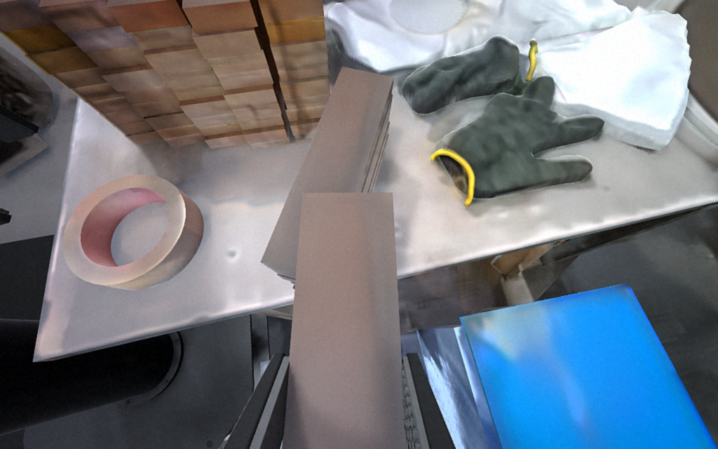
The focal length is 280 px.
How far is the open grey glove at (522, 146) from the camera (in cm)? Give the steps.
Physical size ~ 12.6 cm
Opposite edges: (490, 100), (550, 185)
Apparent size = sqrt((550 - 490)**2 + (185 - 100)**2) = 104 px
Distance from the camera = focal length * physical size / apparent size = 280 * 12.6 / 104 = 33.9 cm
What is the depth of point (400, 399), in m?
0.106
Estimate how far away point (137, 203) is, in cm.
29.6
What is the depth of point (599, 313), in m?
0.148
